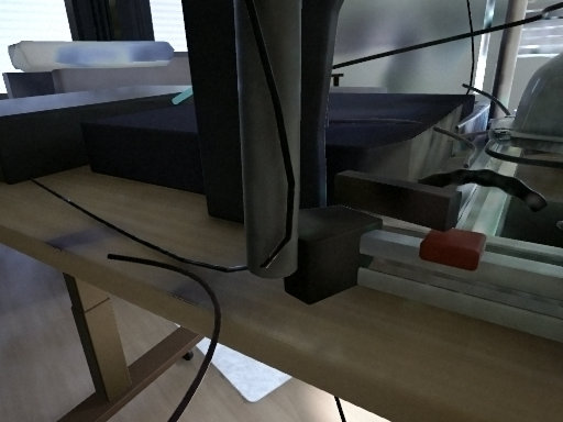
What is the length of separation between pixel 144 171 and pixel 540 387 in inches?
17.74

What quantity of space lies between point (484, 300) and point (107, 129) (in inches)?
18.70

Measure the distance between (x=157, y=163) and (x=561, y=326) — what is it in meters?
0.419

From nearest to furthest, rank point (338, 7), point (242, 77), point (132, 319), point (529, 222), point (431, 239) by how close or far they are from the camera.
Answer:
point (242, 77) < point (431, 239) < point (338, 7) < point (529, 222) < point (132, 319)

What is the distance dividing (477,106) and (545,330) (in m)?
0.603

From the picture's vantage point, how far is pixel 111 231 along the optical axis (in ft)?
1.198

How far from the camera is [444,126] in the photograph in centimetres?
46.4

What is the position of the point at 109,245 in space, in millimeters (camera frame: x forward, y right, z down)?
(337, -150, 30)

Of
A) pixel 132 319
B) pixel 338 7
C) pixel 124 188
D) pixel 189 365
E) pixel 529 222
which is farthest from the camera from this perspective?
pixel 132 319

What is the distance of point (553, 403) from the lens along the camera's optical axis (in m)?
0.169

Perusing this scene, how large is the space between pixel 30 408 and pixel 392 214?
1230 mm

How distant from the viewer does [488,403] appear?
0.170 m

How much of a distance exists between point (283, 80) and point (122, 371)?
1.000 meters

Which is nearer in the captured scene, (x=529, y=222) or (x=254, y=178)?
(x=254, y=178)

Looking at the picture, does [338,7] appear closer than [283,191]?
No

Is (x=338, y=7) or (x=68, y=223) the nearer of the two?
(x=338, y=7)

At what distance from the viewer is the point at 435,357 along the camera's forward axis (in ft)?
0.646

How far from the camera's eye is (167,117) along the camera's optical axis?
0.548 meters

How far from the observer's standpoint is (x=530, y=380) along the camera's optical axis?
18.1 centimetres

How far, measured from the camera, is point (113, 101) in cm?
62.7

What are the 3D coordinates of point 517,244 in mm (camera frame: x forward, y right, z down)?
(224, 136, 19)

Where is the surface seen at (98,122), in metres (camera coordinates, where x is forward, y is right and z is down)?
(0.528, -0.250, -0.121)

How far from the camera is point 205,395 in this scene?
1.073 m
